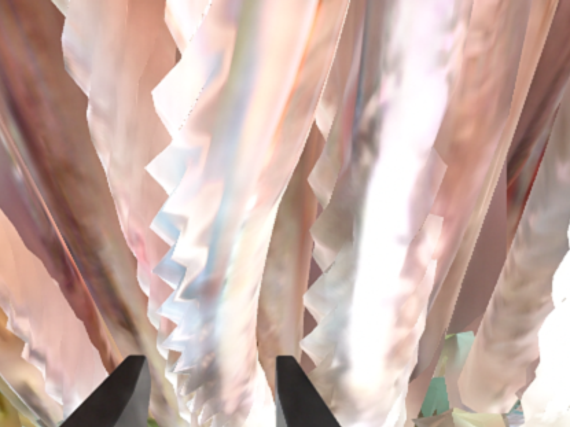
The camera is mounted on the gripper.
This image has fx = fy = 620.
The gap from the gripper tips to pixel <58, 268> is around 40mm.
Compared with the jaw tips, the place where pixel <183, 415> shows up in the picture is lower.
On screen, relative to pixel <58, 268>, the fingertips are lower.
